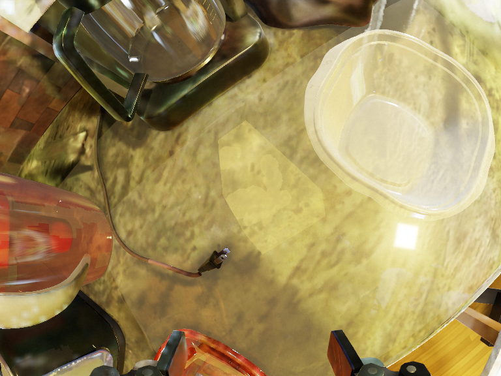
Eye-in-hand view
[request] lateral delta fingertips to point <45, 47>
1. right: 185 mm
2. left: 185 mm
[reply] 2.
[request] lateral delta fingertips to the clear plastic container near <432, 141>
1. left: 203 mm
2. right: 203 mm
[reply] 2.
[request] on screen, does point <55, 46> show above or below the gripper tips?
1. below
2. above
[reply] 2.
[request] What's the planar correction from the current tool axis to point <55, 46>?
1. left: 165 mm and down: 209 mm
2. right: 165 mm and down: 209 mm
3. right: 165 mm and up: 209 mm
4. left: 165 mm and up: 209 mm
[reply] 4.
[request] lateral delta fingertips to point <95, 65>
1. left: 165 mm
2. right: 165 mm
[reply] 1.
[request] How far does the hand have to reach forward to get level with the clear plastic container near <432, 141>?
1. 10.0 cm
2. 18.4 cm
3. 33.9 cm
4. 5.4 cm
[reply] 1.
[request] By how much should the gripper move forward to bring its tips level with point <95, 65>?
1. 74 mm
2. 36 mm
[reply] 1.
